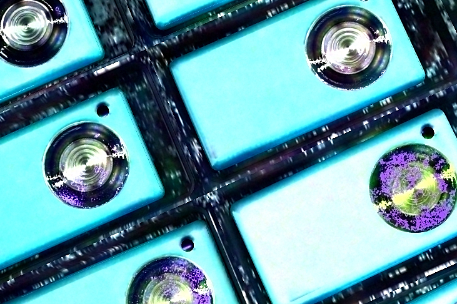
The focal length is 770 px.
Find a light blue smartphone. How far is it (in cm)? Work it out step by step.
Position in the image: (46, 185)
Opposite edges: (29, 124), (78, 235)
Size in the image = √((78 − 29)² + (235 − 124)²) = 121 px
Actual size ≈ 5.5 cm
Distance from the camera = focal length × actual size ÷ size in the image = 770 × 5.5 ÷ 121 = 35.0 cm
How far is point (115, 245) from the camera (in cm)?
34.6
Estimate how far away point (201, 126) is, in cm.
34.7
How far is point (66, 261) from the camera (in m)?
0.341
